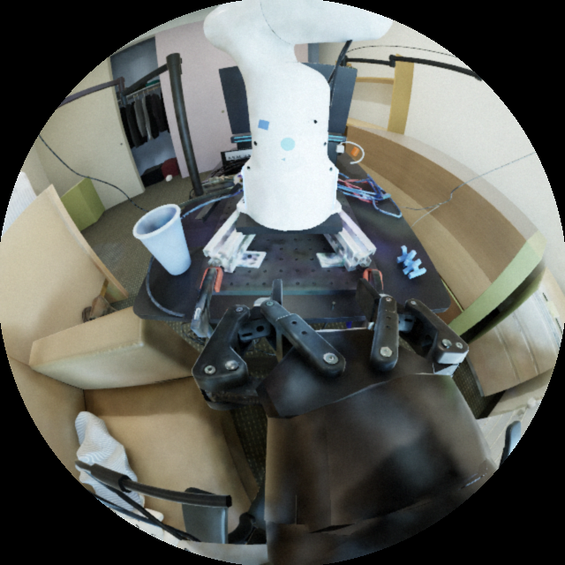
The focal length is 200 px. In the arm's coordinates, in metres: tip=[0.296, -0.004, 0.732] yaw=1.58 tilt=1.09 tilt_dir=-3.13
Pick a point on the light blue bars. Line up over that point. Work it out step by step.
Light blue bars: pixel (406, 261)
Where the gripper would land: (293, 388)
Gap right in the picture ≈ 0.189 m
Gap up in the picture ≈ 0.110 m
Picture right, in the arm's axes = (cos(yaw), sin(yaw)) = (cos(1.58), sin(1.58)) = (-0.009, 1.000)
Picture up, in the arm's axes = (-sin(yaw), cos(yaw)) = (-1.000, -0.009)
Move = gap right * picture right + gap up * picture up = 0.189 * (-0.009, 1.000) + 0.110 * (-1.000, -0.009) = (-0.112, 0.188) m
Goal = tip + move = (0.296, -0.004) + (-0.112, 0.188) = (0.184, 0.184) m
Distance to move = sqrt((-0.112)^2 + 0.188^2) = 0.219 m
Already lined up (within 0.02 m)? 0.219 >= 0.02, so no
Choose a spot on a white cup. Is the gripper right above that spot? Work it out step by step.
White cup: pixel (169, 252)
Where the gripper would land: (293, 388)
Gap right in the picture ≈ -0.213 m
Gap up in the picture ≈ 0.104 m
Picture right, in the arm's axes = (cos(yaw), sin(yaw)) = (cos(1.58), sin(1.58)) = (-0.009, 1.000)
Picture up, in the arm's axes = (-sin(yaw), cos(yaw)) = (-1.000, -0.009)
Move = gap right * picture right + gap up * picture up = -0.213 * (-0.009, 1.000) + 0.104 * (-1.000, -0.009) = (-0.102, -0.214) m
Goal = tip + move = (0.296, -0.004) + (-0.102, -0.214) = (0.194, -0.218) m
Distance to move = sqrt((-0.102)^2 + (-0.214)^2) = 0.237 m
Lined up (within 0.02 m)? 0.237 >= 0.02, so no
